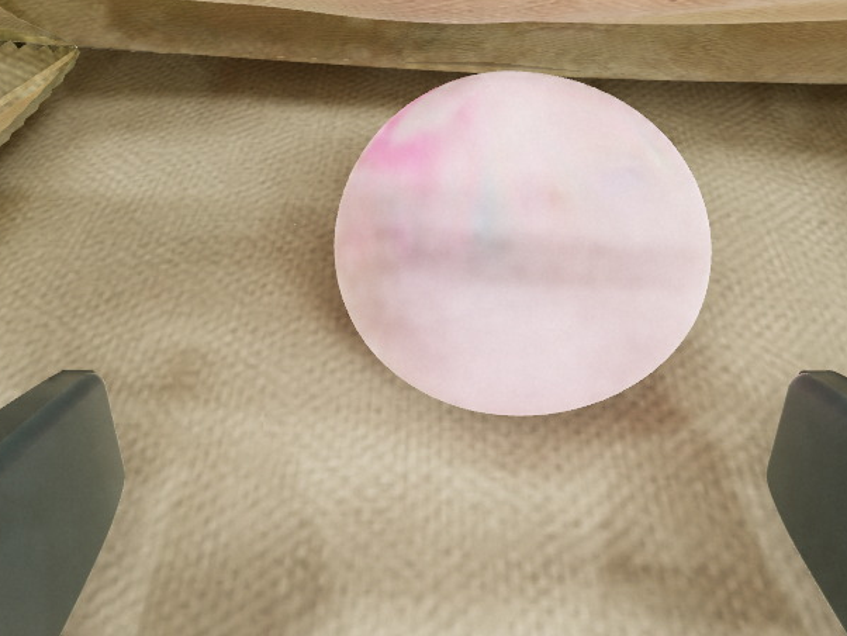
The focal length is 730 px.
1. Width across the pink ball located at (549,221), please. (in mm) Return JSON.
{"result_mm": 62}
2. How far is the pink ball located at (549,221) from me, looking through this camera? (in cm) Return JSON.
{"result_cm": 10.7}
